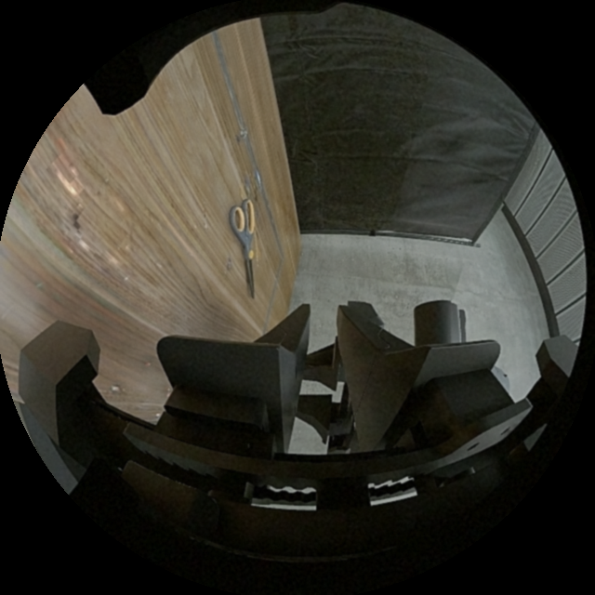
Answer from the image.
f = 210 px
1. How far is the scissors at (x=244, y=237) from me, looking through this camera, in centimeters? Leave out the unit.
36.5
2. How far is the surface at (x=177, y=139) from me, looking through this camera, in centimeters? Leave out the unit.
16.4
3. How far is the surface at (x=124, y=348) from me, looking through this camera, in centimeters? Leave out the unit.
14.8
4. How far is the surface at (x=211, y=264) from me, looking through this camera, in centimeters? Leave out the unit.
29.3
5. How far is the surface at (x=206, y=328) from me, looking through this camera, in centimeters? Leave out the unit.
29.6
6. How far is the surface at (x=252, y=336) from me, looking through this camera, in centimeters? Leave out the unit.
48.5
